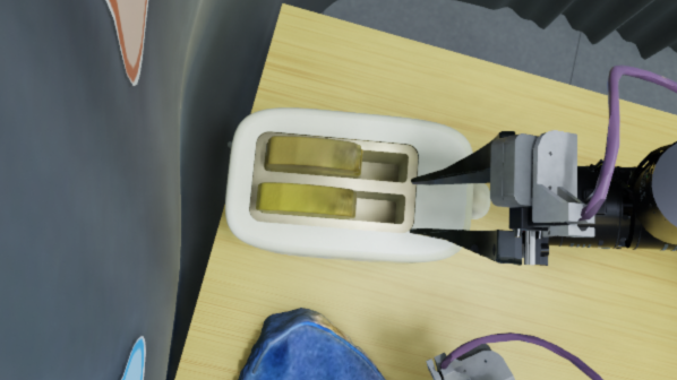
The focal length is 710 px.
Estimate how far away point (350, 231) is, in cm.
64.8
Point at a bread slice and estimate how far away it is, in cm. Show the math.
Location: (281, 200)
Opposite edges: (257, 196), (356, 204)
Size in pixels = sqrt((356 - 257)**2 + (204 - 196)**2) = 99 px
Real size ~ 8.6 cm
Distance from the camera = focal length * real size / size in pixels = 710 * 8.6 / 99 = 61.7 cm
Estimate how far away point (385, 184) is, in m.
0.663
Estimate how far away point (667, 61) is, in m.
1.688
